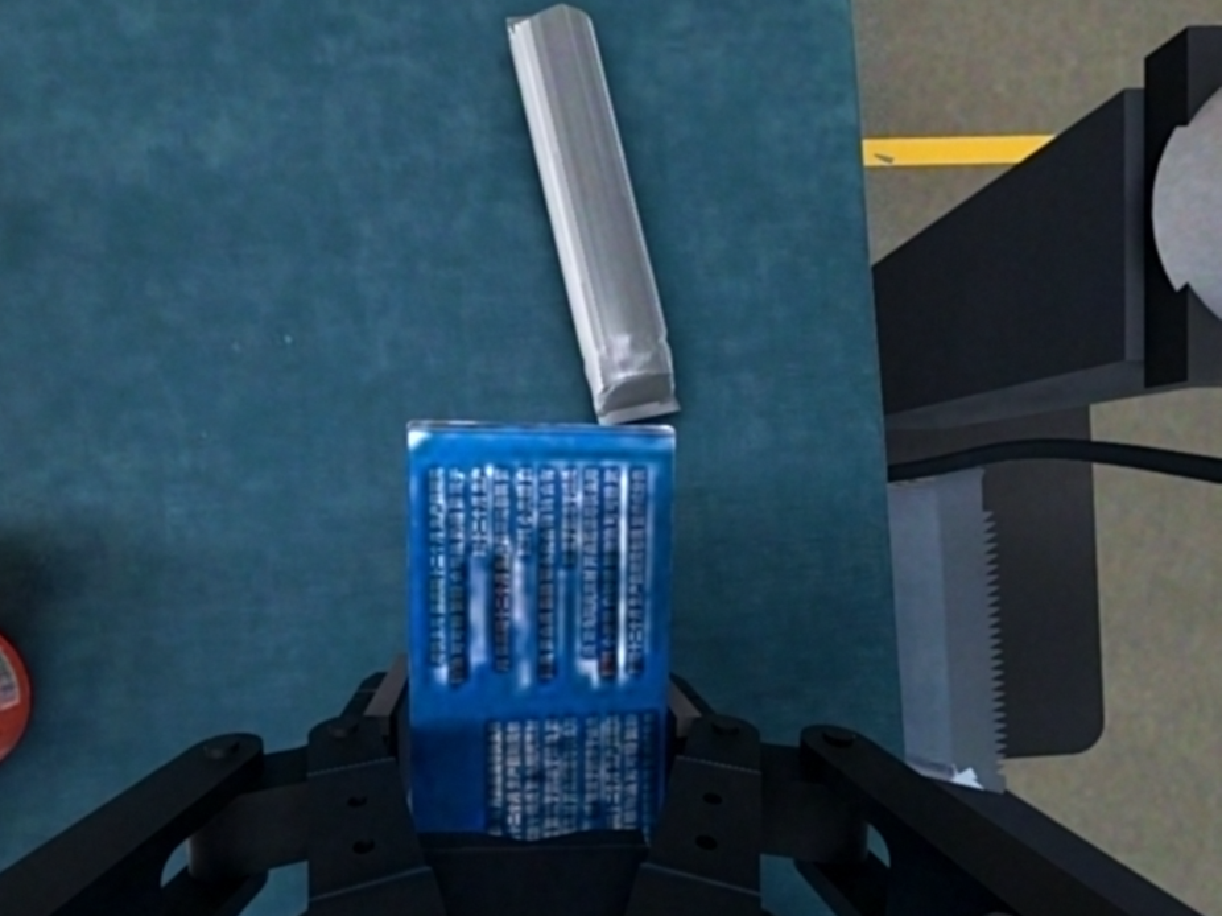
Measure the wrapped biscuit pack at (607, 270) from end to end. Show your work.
Real size ≈ 18.7 cm
Edges: (547, 9), (641, 418)
Size in pixels = sqrt((641 - 547)^2 + (418 - 9)^2) = 420 px
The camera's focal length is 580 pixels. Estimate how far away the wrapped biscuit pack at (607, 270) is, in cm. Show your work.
Depth = focal length * real size / size in pixels = 580 * 18.7 / 420 = 25.8 cm
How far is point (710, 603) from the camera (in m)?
0.30
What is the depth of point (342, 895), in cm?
5.7
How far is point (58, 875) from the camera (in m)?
0.07
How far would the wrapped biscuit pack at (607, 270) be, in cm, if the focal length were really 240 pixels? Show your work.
Depth = focal length * real size / size in pixels = 240 * 18.7 / 420 = 10.7 cm
